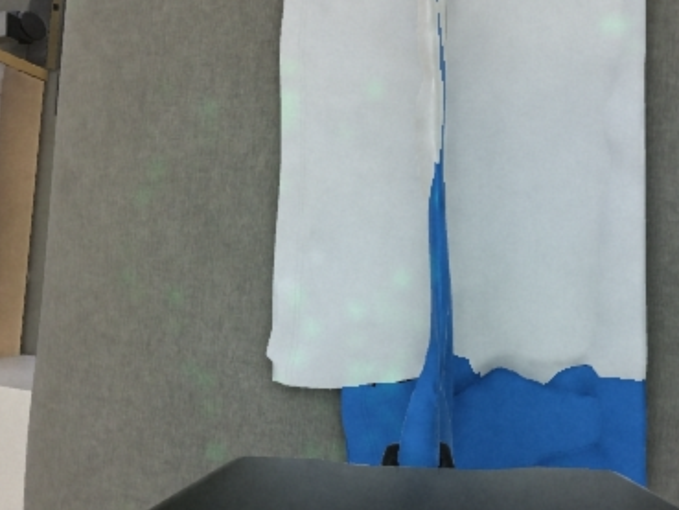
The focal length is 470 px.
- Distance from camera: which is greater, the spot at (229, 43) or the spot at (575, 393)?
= spot at (229, 43)
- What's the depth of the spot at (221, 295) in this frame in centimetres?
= 30.1
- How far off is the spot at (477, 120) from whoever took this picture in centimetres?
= 22.0
